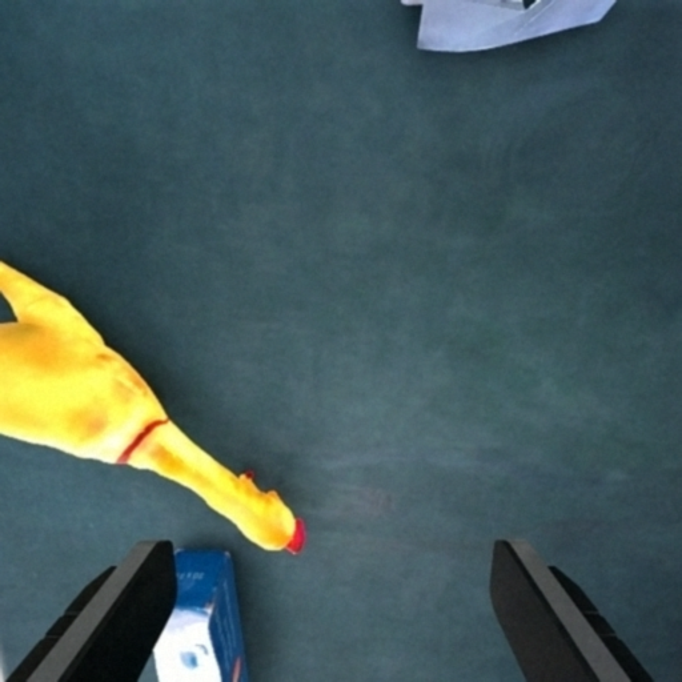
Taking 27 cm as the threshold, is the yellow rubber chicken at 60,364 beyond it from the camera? No
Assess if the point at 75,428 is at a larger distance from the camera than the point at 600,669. Yes
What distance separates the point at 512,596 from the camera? About 7.1 cm from the camera.
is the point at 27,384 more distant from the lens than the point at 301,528 No
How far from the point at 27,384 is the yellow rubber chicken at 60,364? ~1.7 cm
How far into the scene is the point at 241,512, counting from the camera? I'd estimate 21.1 cm.
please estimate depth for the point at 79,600 The point at 79,600 sits about 6.5 cm away.
